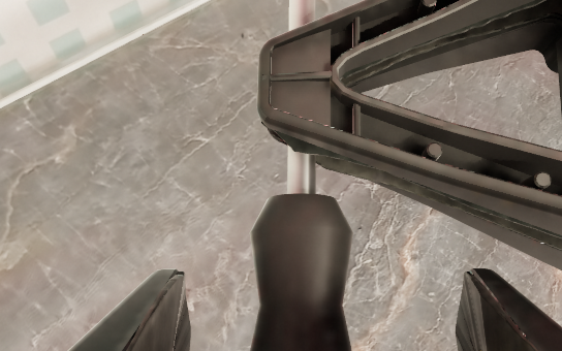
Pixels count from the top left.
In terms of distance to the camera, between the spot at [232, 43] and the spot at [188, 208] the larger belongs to the spot at [232, 43].
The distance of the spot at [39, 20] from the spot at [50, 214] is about 6.9 inches.
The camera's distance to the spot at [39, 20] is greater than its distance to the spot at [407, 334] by 4.0 inches.
